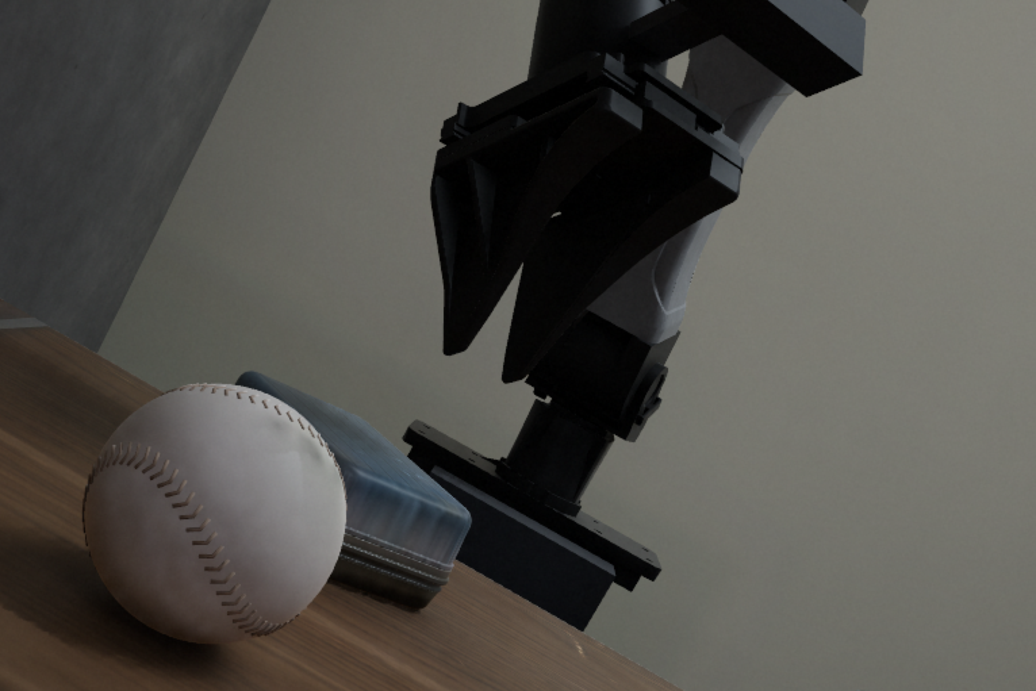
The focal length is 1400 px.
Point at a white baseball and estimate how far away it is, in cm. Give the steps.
Location: (221, 519)
Edge pixels: (123, 606), (308, 422)
Apparent size = √((308 − 123)² + (606 − 422)²) = 261 px
Actual size ≈ 7.1 cm
Distance from the camera = focal length × actual size / apparent size = 1400 × 7.1 / 261 = 38.1 cm
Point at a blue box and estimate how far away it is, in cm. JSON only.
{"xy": [392, 572], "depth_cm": 55.2}
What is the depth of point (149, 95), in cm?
134.5
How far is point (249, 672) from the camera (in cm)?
40.9
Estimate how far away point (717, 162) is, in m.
0.547
